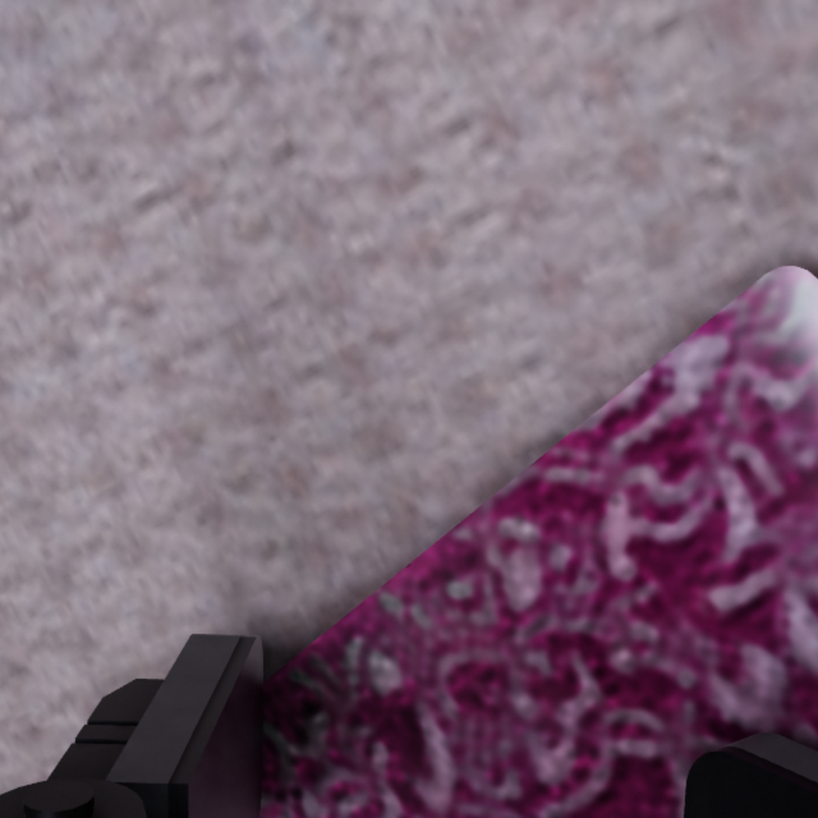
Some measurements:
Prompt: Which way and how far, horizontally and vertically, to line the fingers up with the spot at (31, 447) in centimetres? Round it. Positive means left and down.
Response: 5, -3

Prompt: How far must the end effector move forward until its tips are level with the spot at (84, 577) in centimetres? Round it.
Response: 2

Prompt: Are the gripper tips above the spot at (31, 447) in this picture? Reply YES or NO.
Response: NO

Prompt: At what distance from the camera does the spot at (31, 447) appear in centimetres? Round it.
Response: 16

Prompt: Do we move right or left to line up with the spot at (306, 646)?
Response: left

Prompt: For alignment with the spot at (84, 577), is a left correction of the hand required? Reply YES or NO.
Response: YES

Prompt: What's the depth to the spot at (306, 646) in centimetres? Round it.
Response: 15

